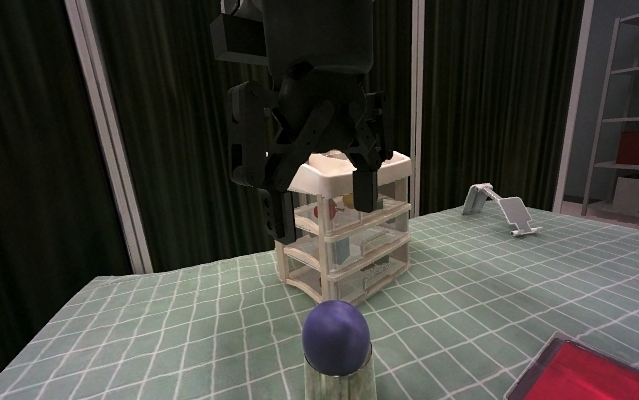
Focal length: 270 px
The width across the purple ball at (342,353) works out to 6 centimeters.
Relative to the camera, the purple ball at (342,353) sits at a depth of 21 centimeters.
